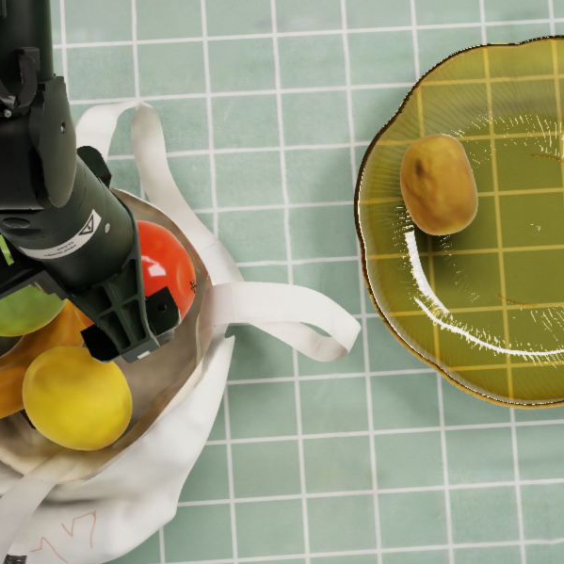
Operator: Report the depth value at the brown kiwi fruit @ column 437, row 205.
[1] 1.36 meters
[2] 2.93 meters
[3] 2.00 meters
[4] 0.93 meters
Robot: 1
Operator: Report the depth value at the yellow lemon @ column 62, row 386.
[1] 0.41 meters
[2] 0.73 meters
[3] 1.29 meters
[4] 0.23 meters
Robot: 3
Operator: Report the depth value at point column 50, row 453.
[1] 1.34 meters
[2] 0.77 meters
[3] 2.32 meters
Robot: 1
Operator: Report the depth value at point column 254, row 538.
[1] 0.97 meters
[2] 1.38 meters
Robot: 2
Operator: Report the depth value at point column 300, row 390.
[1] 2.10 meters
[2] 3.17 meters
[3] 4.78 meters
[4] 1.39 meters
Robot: 4
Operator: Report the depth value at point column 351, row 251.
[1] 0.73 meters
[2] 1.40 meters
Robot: 2
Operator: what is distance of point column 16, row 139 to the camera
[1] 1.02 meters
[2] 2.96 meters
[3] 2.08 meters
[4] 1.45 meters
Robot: 1
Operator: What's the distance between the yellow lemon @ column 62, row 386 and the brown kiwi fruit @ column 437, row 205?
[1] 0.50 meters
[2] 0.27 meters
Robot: 2
